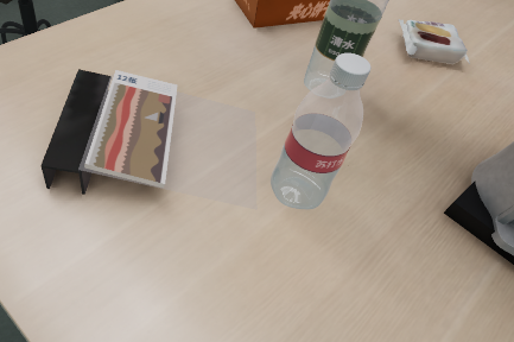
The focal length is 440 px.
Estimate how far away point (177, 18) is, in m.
0.705
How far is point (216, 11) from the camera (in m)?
0.730
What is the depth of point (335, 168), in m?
0.428
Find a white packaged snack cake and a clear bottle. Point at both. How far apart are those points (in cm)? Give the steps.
White packaged snack cake: pixel (446, 45), depth ≈ 67.0 cm
Clear bottle: pixel (299, 165), depth ≈ 42.9 cm
Offset in the image plane ≈ 34.3 cm
Depth offset = 67.0 - 42.9 = 24.1 cm
Total distance = sqrt(offset in the image plane^2 + depth offset^2) = sqrt(34.3^2 + 24.1^2) = 41.9 cm
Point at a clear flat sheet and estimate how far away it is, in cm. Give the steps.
Position in the image: (202, 143)
Opposite edges: (171, 140), (256, 159)
Apparent size = sqrt((256 - 171)^2 + (159 - 140)^2) = 87 px
Real size ≈ 10.4 cm
Distance from the camera = focal length * real size / apparent size = 440 * 10.4 / 87 = 52.6 cm
